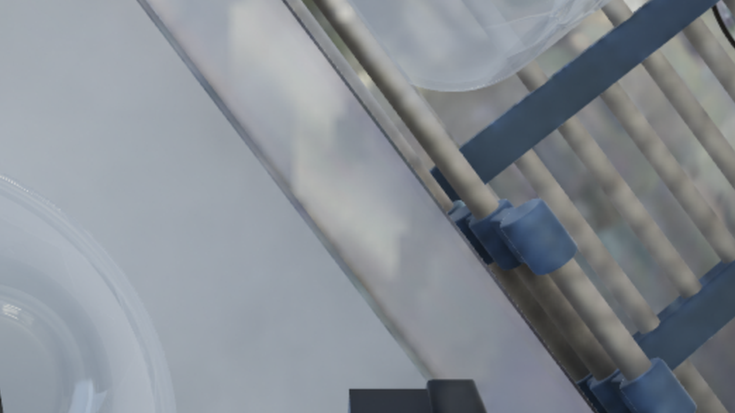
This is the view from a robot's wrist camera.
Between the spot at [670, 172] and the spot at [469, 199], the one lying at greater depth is the spot at [670, 172].
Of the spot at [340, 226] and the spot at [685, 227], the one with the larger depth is the spot at [685, 227].
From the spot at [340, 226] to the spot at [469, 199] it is 50 mm.
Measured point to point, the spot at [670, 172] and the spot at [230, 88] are 163 mm apart.
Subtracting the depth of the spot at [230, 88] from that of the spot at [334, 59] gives 68 mm.
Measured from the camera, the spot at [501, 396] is 224 mm away.
